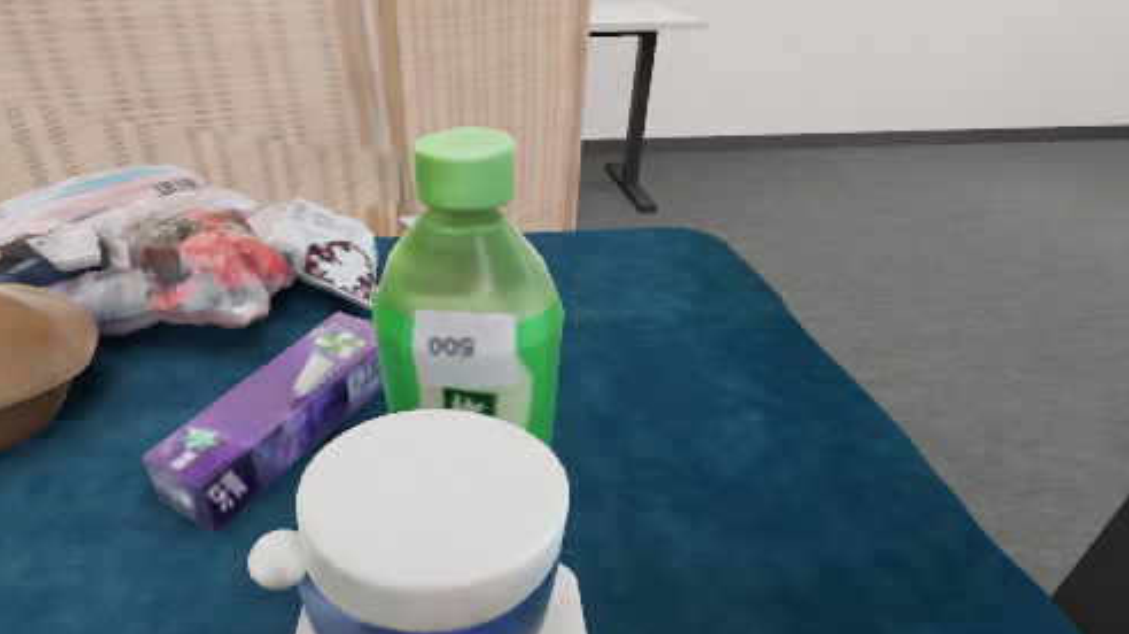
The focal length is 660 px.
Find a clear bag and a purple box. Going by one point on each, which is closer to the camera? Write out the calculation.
Clear bag: pixel (207, 276), depth ≈ 45.9 cm
Purple box: pixel (228, 465), depth ≈ 35.2 cm
Depths: 35.2 < 45.9
Answer: purple box
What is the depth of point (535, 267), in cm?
20.6
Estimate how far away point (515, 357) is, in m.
0.20
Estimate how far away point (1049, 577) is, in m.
1.26
